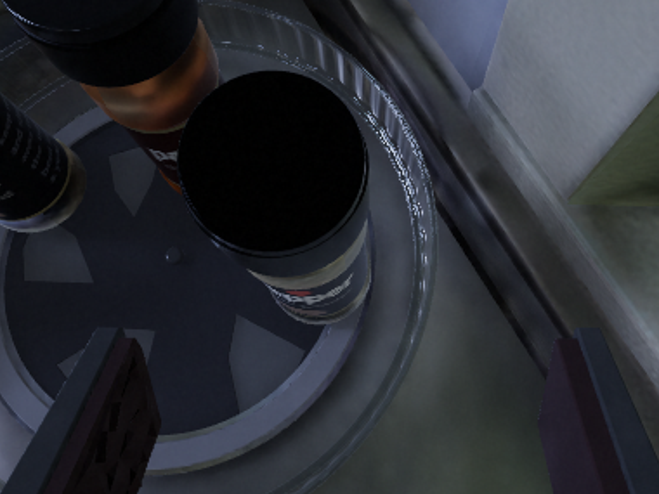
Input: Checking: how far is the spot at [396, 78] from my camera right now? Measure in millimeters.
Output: Maybe 233 millimeters.
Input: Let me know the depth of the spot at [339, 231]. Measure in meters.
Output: About 0.13 meters.
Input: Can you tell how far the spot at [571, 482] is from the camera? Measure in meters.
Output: Somewhere near 0.08 meters.
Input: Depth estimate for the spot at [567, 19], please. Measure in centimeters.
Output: It's roughly 14 centimeters from the lens.
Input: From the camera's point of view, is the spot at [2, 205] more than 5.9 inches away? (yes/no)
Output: yes
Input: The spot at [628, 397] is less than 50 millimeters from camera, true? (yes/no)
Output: no
